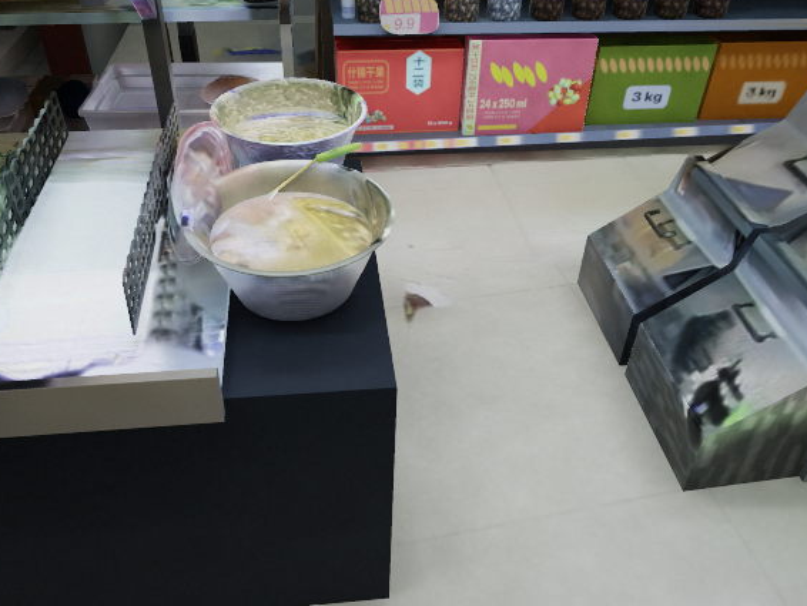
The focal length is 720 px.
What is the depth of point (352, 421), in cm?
116.6
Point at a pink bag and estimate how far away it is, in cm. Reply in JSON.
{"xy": [208, 153], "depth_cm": 133.8}
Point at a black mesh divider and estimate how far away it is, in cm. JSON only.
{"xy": [17, 203], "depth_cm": 135.1}
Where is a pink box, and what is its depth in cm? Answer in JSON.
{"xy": [556, 69], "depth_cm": 283.3}
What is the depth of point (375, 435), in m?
1.193
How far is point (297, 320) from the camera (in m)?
1.248
